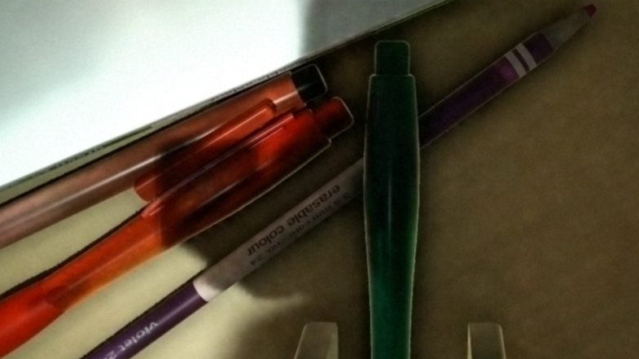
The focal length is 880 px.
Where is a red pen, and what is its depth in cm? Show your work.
Position in the image: (21, 317)
Edges: (148, 206), (173, 246)
Apparent size = √((173 − 148)² + (246 − 206)²) = 47 px
Actual size ≈ 1.2 cm
Depth = focal length × actual size / apparent size = 880 × 1.2 / 47 = 22.5 cm
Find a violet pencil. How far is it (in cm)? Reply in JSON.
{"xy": [332, 198], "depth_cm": 21.6}
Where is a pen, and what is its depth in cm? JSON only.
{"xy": [91, 180], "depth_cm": 21.3}
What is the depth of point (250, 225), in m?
0.224
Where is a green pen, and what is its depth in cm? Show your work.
Position in the image: (400, 116)
Edges: (367, 252), (415, 252)
Apparent size = 415 − 367 = 48 px
Actual size ≈ 1.2 cm
Depth = focal length × actual size / apparent size = 880 × 1.2 / 48 = 22.0 cm
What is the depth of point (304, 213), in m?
0.217
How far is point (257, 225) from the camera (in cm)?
22.4
